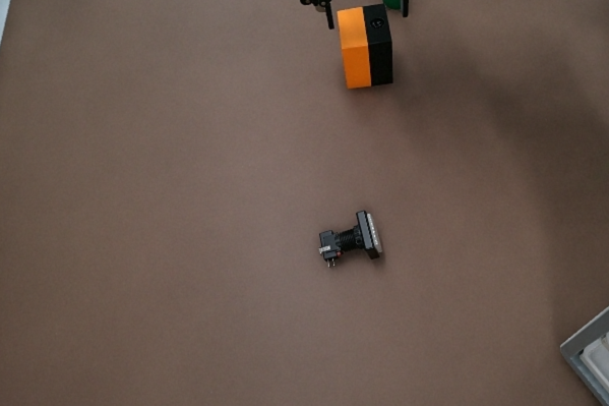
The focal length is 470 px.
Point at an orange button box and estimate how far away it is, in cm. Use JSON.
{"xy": [376, 41], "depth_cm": 58.2}
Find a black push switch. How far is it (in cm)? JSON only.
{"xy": [354, 241], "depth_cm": 51.7}
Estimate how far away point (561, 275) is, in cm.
49.8
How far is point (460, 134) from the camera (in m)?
0.60
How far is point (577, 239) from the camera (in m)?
0.51
